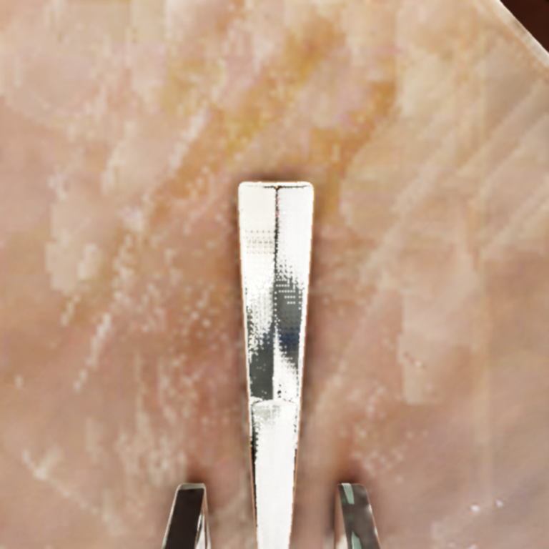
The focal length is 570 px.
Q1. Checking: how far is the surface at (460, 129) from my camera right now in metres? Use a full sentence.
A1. The surface at (460, 129) has a depth from the camera of 0.109 metres.

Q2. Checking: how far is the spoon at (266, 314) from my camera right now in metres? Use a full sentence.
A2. The spoon at (266, 314) has a depth from the camera of 0.118 metres.

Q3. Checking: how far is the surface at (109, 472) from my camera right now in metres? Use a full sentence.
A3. The surface at (109, 472) has a depth from the camera of 0.136 metres.

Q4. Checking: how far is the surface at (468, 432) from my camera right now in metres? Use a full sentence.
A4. The surface at (468, 432) has a depth from the camera of 0.131 metres.

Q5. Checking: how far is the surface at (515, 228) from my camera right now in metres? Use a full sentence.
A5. The surface at (515, 228) has a depth from the camera of 0.115 metres.

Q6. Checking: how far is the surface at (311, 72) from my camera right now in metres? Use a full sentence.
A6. The surface at (311, 72) has a depth from the camera of 0.105 metres.

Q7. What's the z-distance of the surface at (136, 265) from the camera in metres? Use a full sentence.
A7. Looking through the camera, the surface at (136, 265) is about 0.118 metres away.

